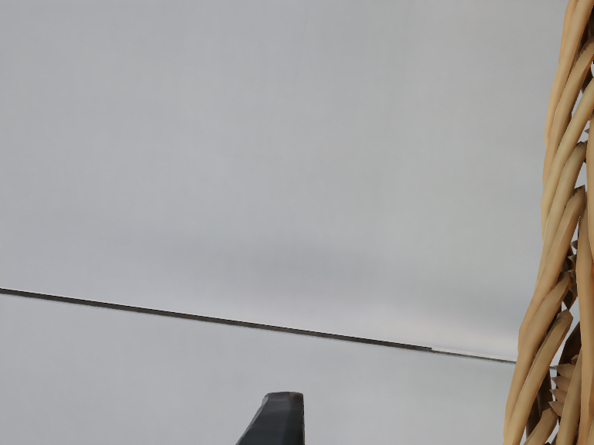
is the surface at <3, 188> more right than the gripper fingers Nope
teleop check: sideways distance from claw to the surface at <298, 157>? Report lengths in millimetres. Left by 56 millimetres
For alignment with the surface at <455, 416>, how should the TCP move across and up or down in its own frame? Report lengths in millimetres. Right by 15 millimetres, then down by 115 millimetres
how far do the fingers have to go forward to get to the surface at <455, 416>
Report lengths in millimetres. About 174 millimetres
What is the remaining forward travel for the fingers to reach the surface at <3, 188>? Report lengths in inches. About 6.3 inches
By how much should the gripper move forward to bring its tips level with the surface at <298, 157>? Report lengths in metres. About 0.189 metres
